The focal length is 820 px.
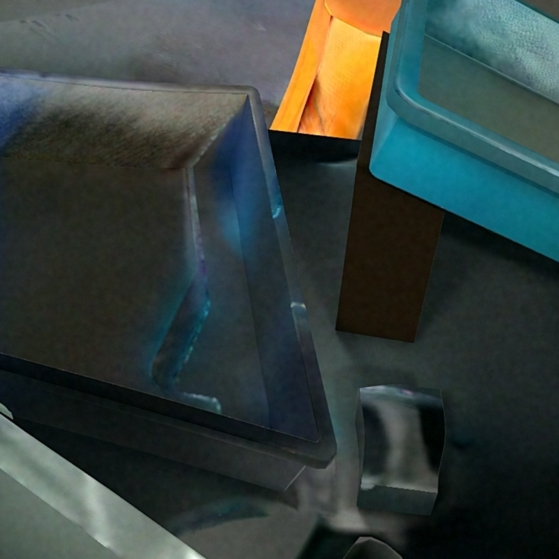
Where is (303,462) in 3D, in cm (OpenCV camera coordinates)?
(1.2, 9.4, 42.0)

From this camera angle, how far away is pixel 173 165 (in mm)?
625

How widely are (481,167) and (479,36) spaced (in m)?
0.227

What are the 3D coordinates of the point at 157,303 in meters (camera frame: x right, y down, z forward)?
(-0.083, 0.016, 0.555)

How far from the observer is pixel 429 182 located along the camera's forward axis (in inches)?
18.10

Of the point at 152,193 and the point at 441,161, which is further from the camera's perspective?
the point at 152,193

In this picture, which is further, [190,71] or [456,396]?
[190,71]

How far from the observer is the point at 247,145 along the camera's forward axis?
1.921 ft

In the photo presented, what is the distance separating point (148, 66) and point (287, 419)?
5.509 feet

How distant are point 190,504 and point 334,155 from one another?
1.214ft

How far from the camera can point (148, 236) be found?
587 millimetres

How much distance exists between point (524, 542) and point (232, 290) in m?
0.247

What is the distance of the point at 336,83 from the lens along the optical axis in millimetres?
1016

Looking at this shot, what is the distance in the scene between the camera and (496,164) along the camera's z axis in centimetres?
43.0

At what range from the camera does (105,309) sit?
542 millimetres

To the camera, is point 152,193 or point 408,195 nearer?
point 408,195

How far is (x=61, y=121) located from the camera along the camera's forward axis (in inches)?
22.71
